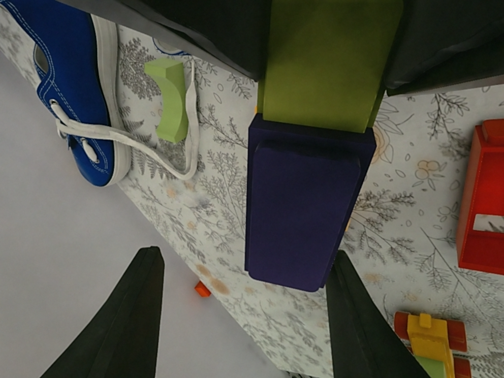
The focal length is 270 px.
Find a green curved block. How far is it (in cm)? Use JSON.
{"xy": [169, 127], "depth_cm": 28.2}
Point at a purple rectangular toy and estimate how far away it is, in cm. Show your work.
Location: (303, 225)
Endpoints: (246, 197), (352, 211)
Size in pixels = sqrt((352 - 246)^2 + (211 - 197)^2) = 107 px
Physical size: about 3.2 cm
Distance = focal length * physical size / size in pixels = 270 * 3.2 / 107 = 8.1 cm
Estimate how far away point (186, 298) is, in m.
0.496
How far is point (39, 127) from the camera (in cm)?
41.4
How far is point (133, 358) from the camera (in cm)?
9.1
